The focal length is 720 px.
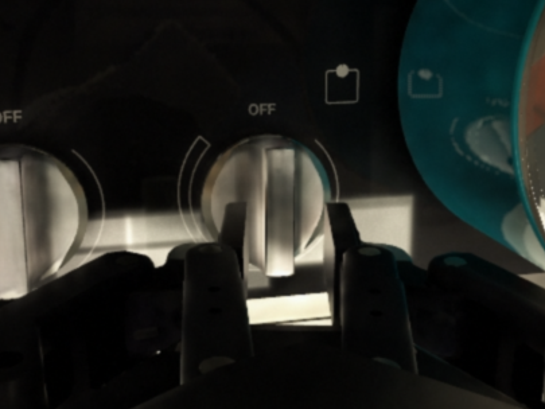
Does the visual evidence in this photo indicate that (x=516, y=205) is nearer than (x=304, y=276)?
Yes

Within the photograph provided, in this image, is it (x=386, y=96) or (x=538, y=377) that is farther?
(x=386, y=96)

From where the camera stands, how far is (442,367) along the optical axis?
0.412 ft

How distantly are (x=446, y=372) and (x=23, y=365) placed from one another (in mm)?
71

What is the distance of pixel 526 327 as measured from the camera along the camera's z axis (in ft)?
0.457

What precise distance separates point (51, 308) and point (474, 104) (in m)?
0.105

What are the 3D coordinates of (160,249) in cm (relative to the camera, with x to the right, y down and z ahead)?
(-3.5, 1.4, 22.6)

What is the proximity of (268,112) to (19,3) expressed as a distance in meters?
0.078

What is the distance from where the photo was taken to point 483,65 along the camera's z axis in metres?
0.165

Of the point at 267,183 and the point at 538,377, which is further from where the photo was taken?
the point at 267,183

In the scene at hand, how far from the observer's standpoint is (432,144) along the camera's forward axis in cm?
20.1

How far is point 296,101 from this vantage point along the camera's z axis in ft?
0.737

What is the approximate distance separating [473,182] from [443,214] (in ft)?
0.211

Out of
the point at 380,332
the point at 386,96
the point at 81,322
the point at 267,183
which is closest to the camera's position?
the point at 380,332

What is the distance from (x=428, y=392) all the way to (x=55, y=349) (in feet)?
0.299

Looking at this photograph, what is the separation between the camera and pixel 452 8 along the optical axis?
0.187 metres

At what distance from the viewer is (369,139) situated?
23.3 cm

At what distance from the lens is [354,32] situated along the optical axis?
224 millimetres

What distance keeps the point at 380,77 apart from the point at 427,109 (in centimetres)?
3.5

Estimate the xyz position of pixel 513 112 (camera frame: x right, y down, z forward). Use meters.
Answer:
(0.051, -0.020, 0.153)

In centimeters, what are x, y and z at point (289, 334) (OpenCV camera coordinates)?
(0.3, 2.5, 13.6)

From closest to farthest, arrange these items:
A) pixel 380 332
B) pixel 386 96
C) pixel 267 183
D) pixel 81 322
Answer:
pixel 380 332 < pixel 81 322 < pixel 267 183 < pixel 386 96

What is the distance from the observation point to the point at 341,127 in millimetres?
230
